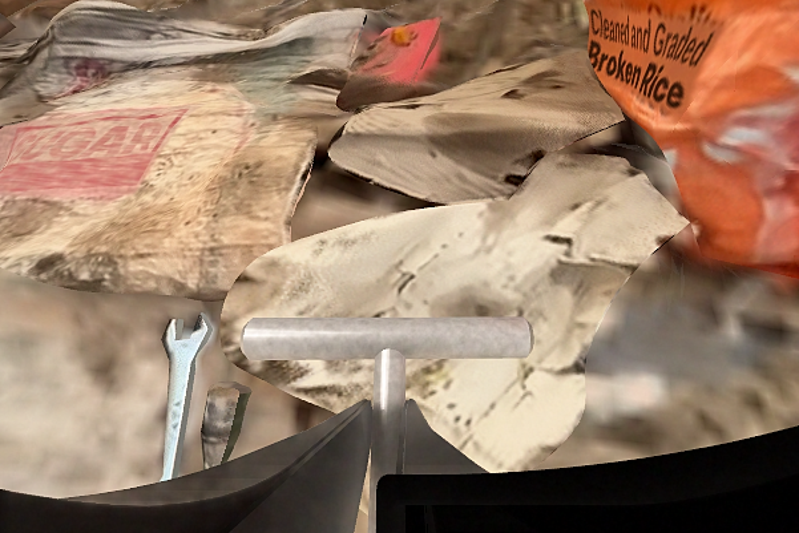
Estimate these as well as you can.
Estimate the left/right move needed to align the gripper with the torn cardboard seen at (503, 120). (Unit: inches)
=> For the torn cardboard seen at (503, 120): 2.5in right.
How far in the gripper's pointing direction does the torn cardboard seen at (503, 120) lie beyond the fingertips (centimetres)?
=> Still 17.8cm.
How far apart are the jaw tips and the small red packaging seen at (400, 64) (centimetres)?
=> Around 33.1cm to the small red packaging seen at (400, 64).
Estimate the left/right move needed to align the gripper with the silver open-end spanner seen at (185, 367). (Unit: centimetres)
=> 13.9cm left, roughly.
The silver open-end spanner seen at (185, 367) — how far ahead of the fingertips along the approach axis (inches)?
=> 3.2in from the fingertips.
